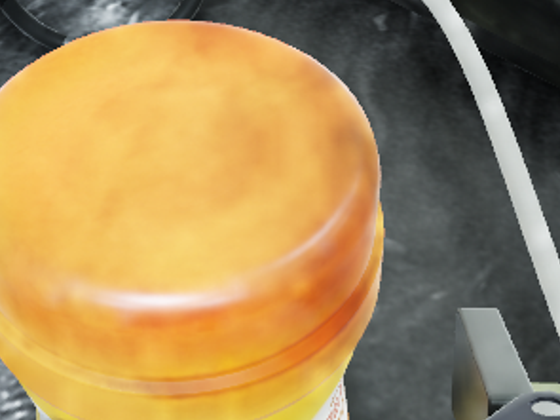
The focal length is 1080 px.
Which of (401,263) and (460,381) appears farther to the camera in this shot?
(401,263)

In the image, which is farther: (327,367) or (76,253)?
(327,367)

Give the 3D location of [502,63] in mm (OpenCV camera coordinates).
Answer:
(94, -62, 459)

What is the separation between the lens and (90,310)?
0.160m

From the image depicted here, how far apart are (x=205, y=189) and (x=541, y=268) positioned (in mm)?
202

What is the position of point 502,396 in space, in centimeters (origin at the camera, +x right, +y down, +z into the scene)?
(3.4, 2.8, 16.3)

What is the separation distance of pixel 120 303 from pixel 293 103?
0.049 metres

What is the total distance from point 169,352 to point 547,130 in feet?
0.985

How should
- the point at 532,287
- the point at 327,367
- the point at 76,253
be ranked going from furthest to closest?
the point at 532,287 → the point at 327,367 → the point at 76,253

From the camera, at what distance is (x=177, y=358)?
165 mm

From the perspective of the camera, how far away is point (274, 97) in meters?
0.187

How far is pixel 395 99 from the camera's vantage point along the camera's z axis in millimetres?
443

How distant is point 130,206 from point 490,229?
248mm

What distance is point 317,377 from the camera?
0.599 ft

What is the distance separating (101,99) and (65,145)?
0.040ft

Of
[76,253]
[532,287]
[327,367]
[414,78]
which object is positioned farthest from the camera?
[414,78]

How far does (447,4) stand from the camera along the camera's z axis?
41.9 centimetres

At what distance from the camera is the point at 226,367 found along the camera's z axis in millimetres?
169

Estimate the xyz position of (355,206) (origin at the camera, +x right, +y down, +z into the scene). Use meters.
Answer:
(0.012, -0.001, 0.172)

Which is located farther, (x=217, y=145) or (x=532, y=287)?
(x=532, y=287)

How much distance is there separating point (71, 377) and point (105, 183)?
3.1 cm

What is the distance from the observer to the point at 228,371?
6.70 inches

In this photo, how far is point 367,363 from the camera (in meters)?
0.356
